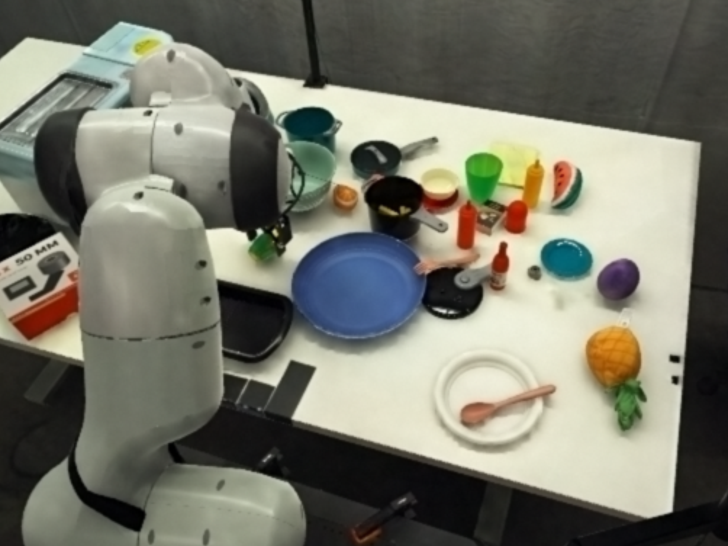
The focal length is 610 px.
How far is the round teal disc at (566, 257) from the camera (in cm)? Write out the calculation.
Physical size ≈ 9.6 cm
Edge pixels: (541, 257), (591, 257)
Size in the image = 591 - 541 = 50 px
Distance from the camera = focal length * physical size / size in the image = 610 * 9.6 / 50 = 117.1 cm
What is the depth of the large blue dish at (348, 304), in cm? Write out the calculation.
Physical size ≈ 25.2 cm
Edge pixels: (291, 285), (425, 285)
Size in the image = 425 - 291 = 134 px
Distance from the camera = focal length * physical size / size in the image = 610 * 25.2 / 134 = 114.7 cm
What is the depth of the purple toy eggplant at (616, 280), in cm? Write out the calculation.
Physical size ≈ 7.8 cm
Edge pixels: (599, 289), (638, 270)
Size in the image = sqrt((638 - 599)^2 + (289 - 270)^2) = 43 px
Distance from the camera = focal length * physical size / size in the image = 610 * 7.8 / 43 = 110.7 cm
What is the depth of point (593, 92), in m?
1.603
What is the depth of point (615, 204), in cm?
126.6
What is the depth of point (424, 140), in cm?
137.1
